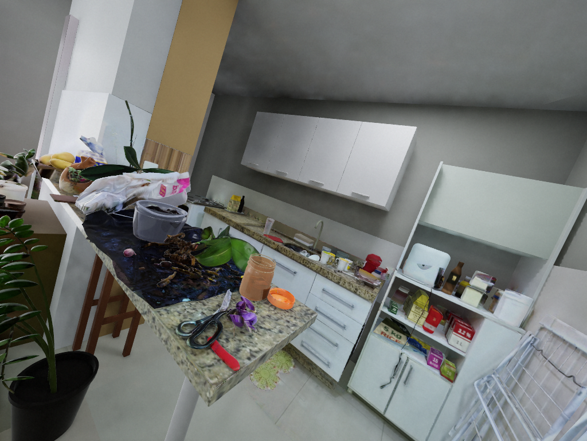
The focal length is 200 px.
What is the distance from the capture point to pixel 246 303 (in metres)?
0.44

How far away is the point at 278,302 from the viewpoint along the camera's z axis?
0.53m

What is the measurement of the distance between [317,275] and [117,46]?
1917 millimetres

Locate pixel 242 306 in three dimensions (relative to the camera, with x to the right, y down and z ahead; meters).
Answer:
(-0.107, 0.181, 0.428)

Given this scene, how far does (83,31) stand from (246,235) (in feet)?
6.47

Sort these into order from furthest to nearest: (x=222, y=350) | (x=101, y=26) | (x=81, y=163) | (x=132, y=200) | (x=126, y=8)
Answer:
(x=101, y=26), (x=126, y=8), (x=81, y=163), (x=132, y=200), (x=222, y=350)

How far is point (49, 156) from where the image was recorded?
0.91 m

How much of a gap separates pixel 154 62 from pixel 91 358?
162.4 centimetres

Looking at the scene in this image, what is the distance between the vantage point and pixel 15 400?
78.7cm

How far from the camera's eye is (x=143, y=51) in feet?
3.65

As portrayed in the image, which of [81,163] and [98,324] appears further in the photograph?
[98,324]

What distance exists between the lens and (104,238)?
0.57 meters

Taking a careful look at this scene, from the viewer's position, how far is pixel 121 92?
3.610ft

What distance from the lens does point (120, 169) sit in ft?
2.89

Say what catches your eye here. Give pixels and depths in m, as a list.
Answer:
- white folding drying rack (552,433): 0.739 m
- stool (96,269): 1.226 m
- green orchid plant (223,248): 0.639 m
- green leafy floor plant (61,387): 0.901 m

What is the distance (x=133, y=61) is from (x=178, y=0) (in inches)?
17.71

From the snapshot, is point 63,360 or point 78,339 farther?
point 78,339

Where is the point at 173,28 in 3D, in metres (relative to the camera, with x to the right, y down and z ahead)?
(-0.697, -1.116, 1.184)
